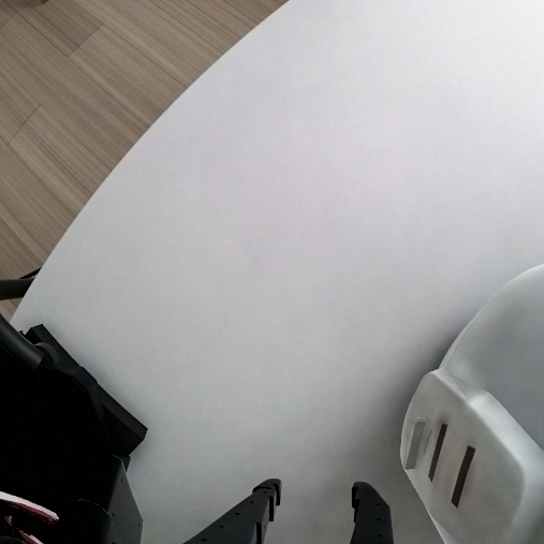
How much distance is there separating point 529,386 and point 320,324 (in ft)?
0.370

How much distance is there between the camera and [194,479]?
18.3 cm

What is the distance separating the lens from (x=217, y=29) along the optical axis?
0.891m

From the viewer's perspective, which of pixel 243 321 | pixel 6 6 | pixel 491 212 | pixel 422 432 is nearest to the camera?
pixel 422 432

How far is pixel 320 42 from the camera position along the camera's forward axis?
0.619ft

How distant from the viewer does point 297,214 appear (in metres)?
0.189

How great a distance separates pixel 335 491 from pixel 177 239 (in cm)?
17.3

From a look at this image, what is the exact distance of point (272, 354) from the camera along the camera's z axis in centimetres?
18.8

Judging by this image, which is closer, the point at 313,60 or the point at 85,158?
the point at 313,60

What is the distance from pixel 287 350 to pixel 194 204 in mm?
89

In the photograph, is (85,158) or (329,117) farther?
(85,158)

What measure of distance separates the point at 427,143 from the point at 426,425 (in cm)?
16.2

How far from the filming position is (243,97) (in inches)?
7.20

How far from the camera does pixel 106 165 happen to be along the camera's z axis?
0.861 meters

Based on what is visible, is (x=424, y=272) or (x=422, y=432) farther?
(x=424, y=272)

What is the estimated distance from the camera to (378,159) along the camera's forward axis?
0.640ft

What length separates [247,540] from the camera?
97 mm

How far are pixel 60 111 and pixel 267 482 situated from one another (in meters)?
1.049

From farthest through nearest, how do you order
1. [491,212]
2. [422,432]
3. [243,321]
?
[491,212] → [243,321] → [422,432]

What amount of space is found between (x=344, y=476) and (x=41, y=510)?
0.574 feet

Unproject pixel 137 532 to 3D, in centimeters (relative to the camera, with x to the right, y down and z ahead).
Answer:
(-6.3, 11.5, 12.6)

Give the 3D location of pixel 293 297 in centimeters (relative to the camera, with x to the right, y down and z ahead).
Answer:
(1.1, 1.3, 18.9)

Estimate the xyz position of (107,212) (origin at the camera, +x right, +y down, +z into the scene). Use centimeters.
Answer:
(-8.5, -2.8, 17.4)
